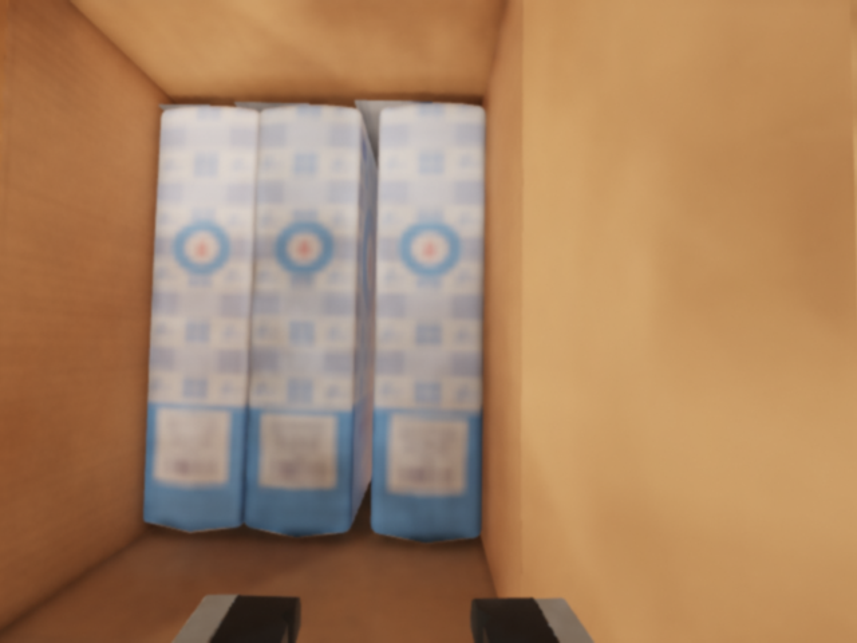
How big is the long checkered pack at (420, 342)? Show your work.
True size ≈ 35.2 cm
Edge pixels: (420, 101), (420, 542)
Size in pixels = 542 - 101 = 441 px
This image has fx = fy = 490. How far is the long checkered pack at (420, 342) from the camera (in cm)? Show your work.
Depth = focal length · true size / size in pixels = 490 · 35.2 / 441 = 39.1 cm
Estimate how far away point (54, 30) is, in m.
0.299
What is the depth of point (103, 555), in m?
0.351
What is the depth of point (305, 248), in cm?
39.9
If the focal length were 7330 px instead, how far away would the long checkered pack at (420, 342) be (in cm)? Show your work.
Depth = focal length · true size / size in pixels = 7330 · 35.2 / 441 = 585.1 cm
